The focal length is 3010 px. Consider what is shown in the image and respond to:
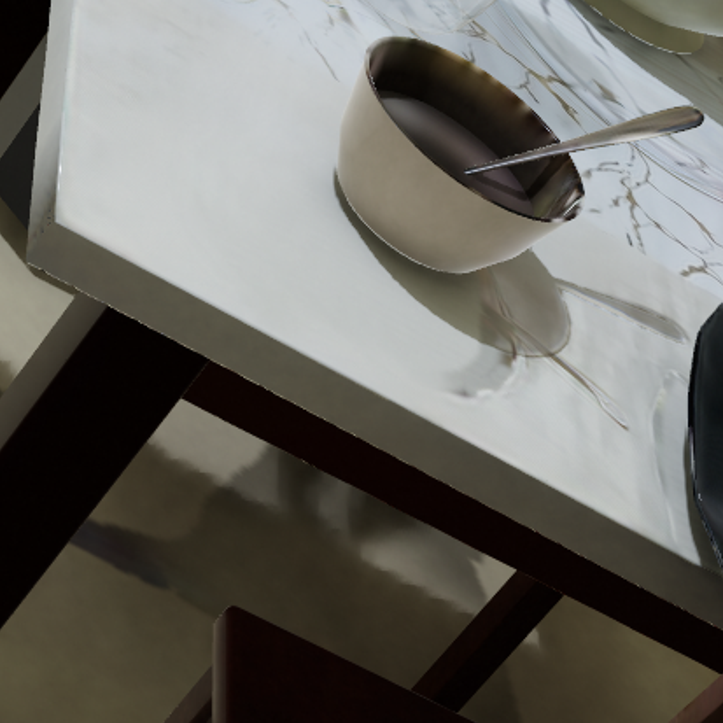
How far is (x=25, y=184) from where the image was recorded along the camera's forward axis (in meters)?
2.807

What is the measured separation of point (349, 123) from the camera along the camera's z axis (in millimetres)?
1503

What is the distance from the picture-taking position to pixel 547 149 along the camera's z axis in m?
1.558

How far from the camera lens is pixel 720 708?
131.6 cm

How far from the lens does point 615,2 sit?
1.928 metres

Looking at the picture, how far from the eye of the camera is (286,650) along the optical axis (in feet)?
6.175

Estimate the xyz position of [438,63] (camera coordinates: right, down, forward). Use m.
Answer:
(0.040, -0.155, 1.568)

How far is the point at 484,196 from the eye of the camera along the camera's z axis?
1464 millimetres

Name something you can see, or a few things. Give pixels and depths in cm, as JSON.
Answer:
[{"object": "metal utensil", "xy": [683, 121], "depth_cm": 157.6}]

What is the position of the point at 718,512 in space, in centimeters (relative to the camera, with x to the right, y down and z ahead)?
(17.5, 7.4, 147.4)

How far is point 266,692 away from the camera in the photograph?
6.028ft
